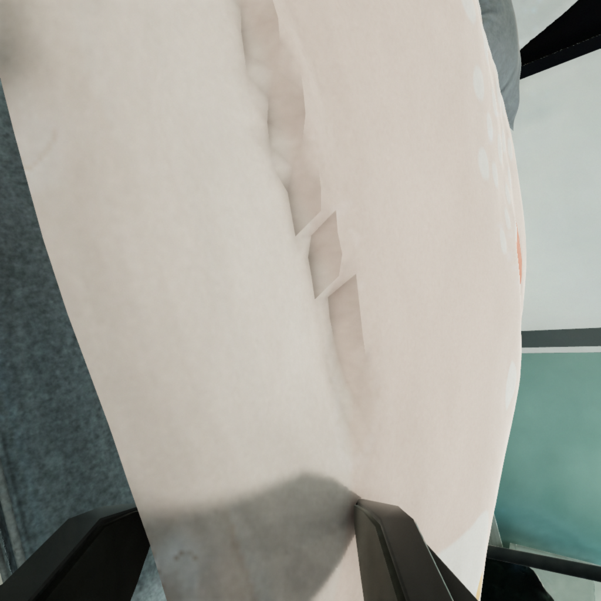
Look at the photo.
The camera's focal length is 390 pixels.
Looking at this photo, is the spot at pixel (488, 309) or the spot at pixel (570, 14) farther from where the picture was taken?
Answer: the spot at pixel (570, 14)
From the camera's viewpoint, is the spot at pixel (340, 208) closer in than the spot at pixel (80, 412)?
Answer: yep
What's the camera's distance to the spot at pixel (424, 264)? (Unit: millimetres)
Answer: 123mm
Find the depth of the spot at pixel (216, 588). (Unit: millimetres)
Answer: 78mm
